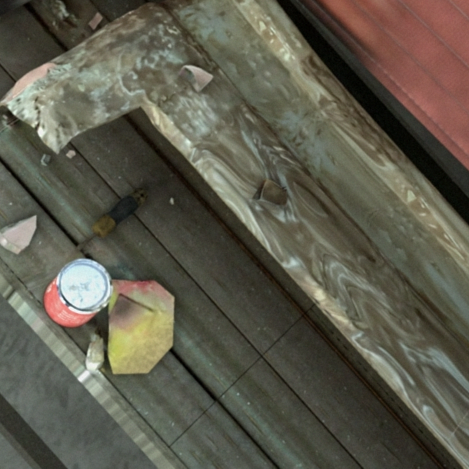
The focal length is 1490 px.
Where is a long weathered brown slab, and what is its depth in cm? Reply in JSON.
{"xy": [420, 301], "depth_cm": 189.7}
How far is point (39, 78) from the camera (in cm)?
181.0
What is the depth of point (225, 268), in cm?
203.2
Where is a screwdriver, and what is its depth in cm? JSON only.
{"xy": [136, 201], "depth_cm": 198.7}
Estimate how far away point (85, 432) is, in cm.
251.2
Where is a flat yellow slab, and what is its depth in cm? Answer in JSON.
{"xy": [132, 307], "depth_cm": 193.9}
